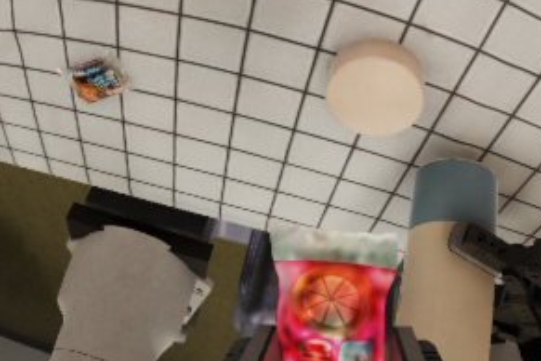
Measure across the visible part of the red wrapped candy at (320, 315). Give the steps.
Physical size ≈ 3.6 cm
Edges: (275, 317), (384, 313)
Apparent size = √((384 − 275)² + (317 − 313)²) = 109 px
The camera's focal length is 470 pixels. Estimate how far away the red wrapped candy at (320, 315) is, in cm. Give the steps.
Distance = focal length × physical size / apparent size = 470 × 3.6 / 109 = 15.5 cm
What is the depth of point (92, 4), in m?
0.263
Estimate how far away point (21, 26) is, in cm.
27.6
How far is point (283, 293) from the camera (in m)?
0.150
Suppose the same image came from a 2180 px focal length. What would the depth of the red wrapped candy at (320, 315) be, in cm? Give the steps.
Distance = focal length × physical size / apparent size = 2180 × 3.6 / 109 = 72.0 cm
